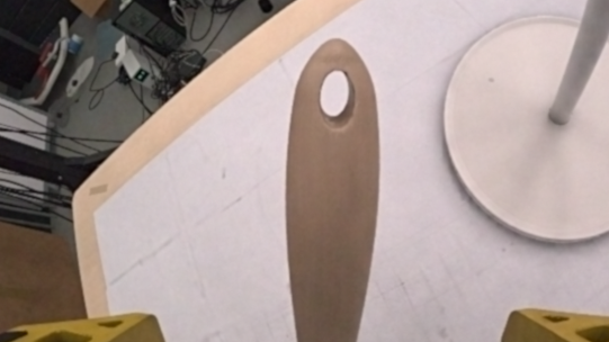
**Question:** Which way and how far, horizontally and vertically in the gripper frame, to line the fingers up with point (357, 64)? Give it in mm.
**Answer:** Right: 5 millimeters; up: 66 millimeters

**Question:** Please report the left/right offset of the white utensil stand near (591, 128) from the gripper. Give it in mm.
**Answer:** Right: 219 millimeters

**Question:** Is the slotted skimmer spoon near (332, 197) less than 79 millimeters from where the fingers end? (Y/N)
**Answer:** Y

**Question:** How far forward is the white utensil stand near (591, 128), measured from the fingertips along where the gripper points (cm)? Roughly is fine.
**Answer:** 18 centimeters

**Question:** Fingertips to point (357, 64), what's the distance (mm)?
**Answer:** 68 millimeters

